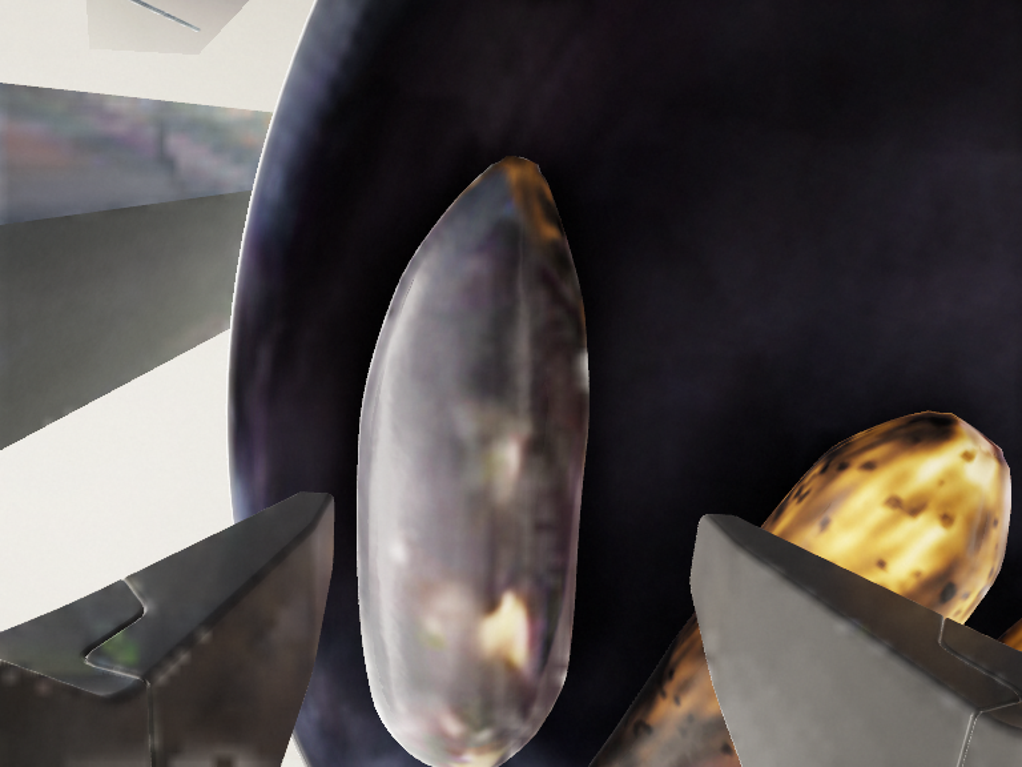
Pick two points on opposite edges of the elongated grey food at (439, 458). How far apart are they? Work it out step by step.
Actual size: about 3.2 cm
Endpoints: (358, 453), (583, 469)
Size in pixels = sqrt((583 - 358)^2 + (469 - 453)^2) = 226 px
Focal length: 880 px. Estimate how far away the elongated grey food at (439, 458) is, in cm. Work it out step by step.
Distance from the camera = focal length * actual size / size in pixels = 880 * 3.2 / 226 = 12.5 cm
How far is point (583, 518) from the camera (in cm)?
14.6
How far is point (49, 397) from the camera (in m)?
0.479
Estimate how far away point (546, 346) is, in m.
0.116
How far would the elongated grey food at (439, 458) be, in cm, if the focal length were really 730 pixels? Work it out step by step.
Distance from the camera = focal length * actual size / size in pixels = 730 * 3.2 / 226 = 10.3 cm
